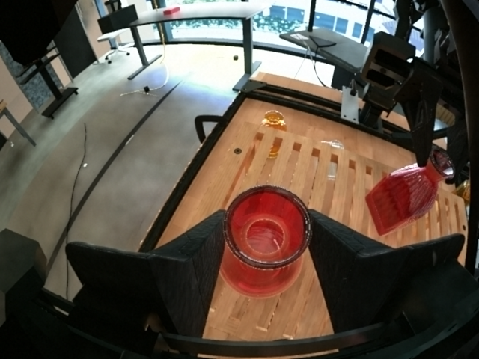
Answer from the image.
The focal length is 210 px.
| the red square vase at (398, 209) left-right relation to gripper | Right. |
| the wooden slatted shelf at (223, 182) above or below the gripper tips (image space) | Above. |
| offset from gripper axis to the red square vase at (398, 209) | Right by 5.2 in, down by 0.8 in. |
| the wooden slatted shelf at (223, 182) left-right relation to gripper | Left. |
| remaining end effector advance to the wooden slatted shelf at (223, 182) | 4.8 in. |
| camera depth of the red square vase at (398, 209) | 6.0 in. |
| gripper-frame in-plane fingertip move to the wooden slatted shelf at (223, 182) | Left by 1.5 in, down by 1.0 in. |
